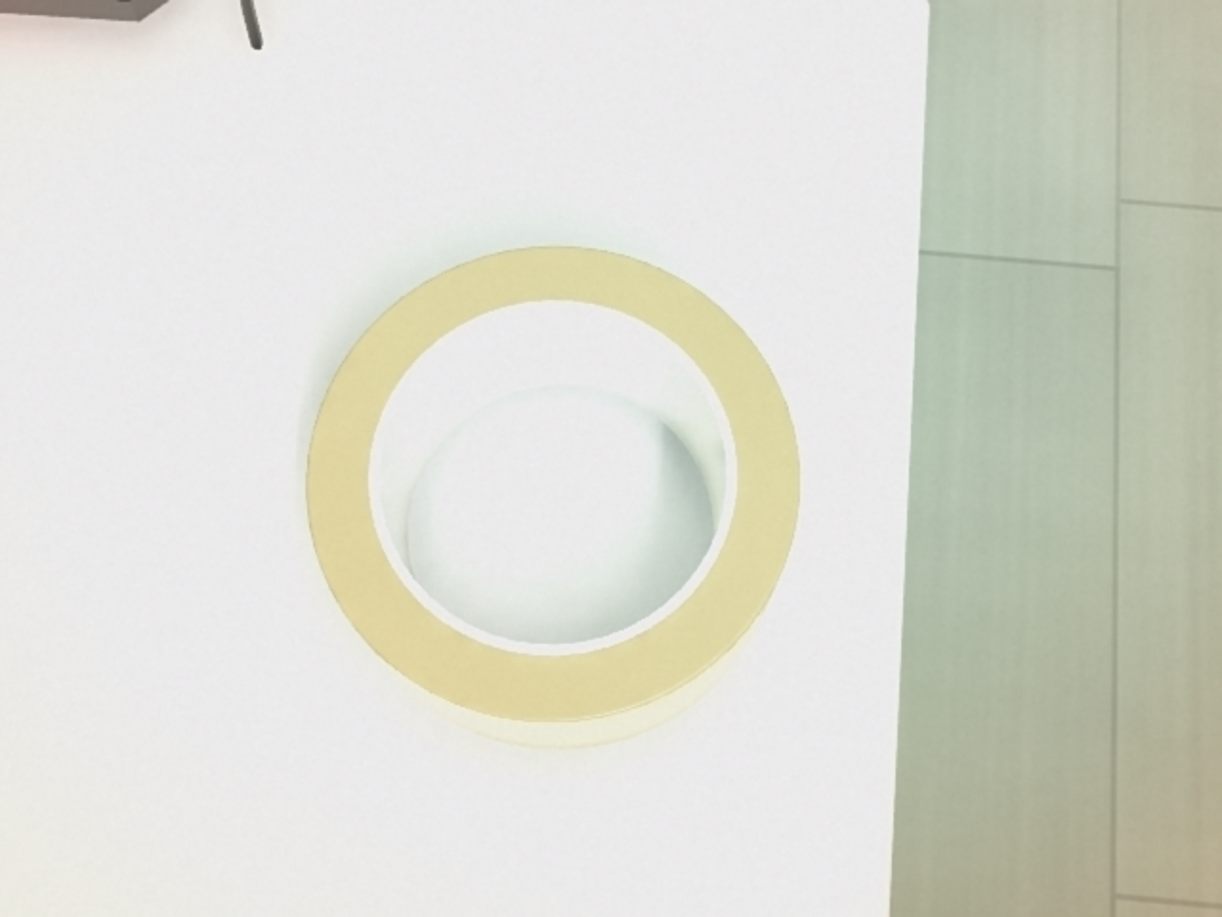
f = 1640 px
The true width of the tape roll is four inches.
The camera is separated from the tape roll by fourteen inches.
